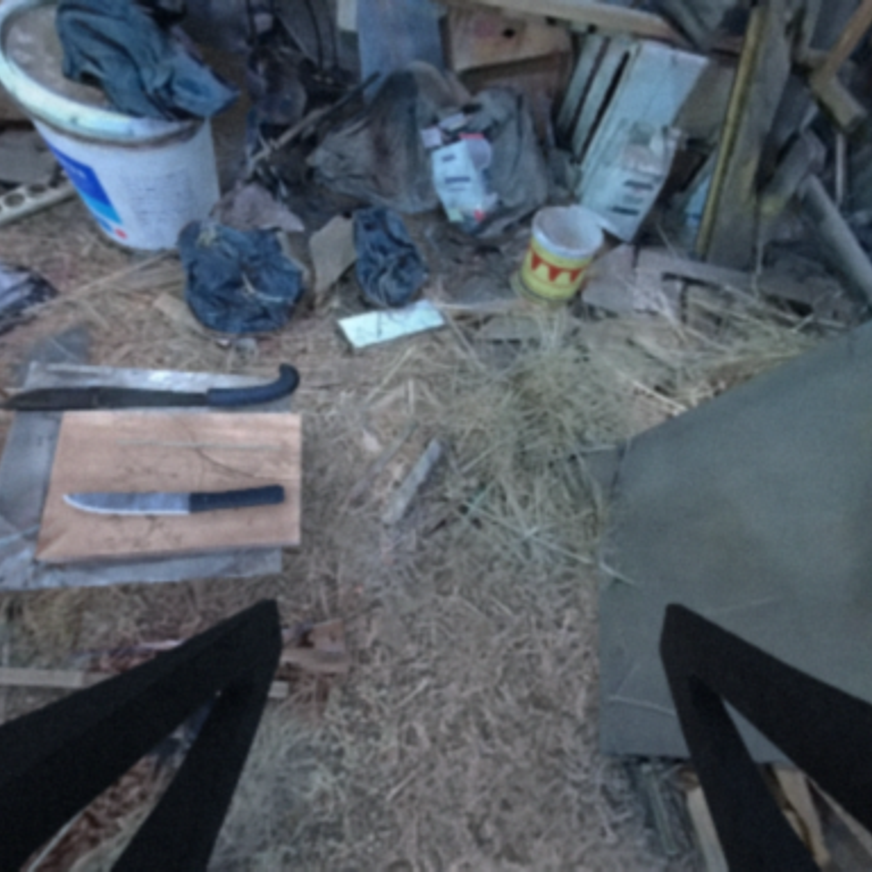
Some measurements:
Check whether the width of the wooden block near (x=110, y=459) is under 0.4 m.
yes
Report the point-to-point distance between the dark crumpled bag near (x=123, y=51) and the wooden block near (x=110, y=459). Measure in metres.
Somewhere around 0.635 m.
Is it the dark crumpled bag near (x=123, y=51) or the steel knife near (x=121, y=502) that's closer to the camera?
That would be the steel knife.
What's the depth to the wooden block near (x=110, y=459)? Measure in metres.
Roughly 0.600 m from the viewpoint.
